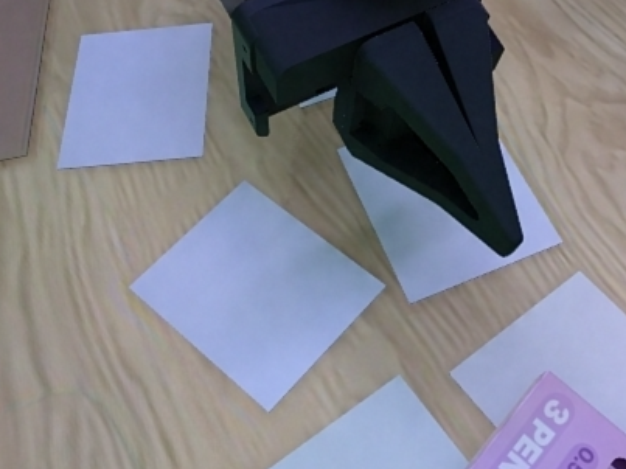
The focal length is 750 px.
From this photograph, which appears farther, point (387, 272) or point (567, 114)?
point (567, 114)

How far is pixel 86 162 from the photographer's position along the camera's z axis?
468 mm

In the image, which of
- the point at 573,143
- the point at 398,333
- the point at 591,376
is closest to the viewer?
the point at 591,376

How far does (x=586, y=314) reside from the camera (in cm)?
37.0

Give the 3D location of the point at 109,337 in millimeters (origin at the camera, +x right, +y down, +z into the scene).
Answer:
(-107, 55, 407)

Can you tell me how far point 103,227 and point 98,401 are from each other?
10.5 cm

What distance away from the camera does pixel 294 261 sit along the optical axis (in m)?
0.411

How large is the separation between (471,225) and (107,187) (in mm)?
270

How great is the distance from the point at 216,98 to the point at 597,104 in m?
0.233

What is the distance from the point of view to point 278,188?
1.442 feet

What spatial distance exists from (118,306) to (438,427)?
0.184m

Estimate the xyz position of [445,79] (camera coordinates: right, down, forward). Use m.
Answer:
(0.041, -0.048, 0.233)

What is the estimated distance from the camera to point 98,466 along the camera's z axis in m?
0.373

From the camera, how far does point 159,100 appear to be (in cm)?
48.5

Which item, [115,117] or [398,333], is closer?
[398,333]

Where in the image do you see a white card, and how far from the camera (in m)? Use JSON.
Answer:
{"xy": [269, 260], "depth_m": 0.414}

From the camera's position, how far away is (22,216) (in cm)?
45.7

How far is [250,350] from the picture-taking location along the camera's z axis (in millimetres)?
389
